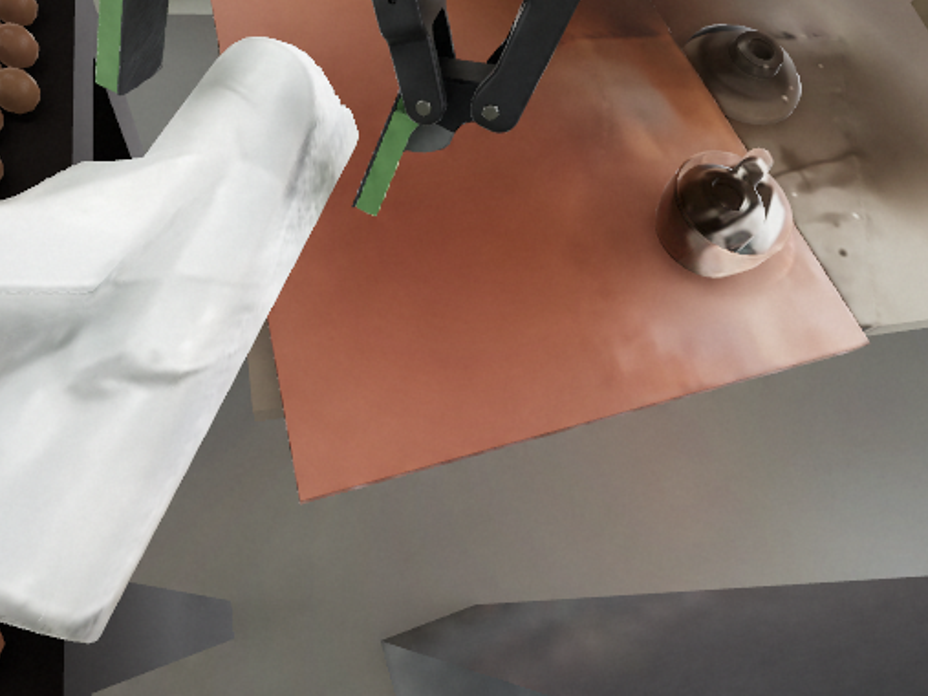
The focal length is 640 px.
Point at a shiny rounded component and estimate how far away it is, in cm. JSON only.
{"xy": [745, 202], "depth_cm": 58.6}
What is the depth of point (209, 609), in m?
0.621
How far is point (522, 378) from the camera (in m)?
0.536
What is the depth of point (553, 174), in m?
0.631
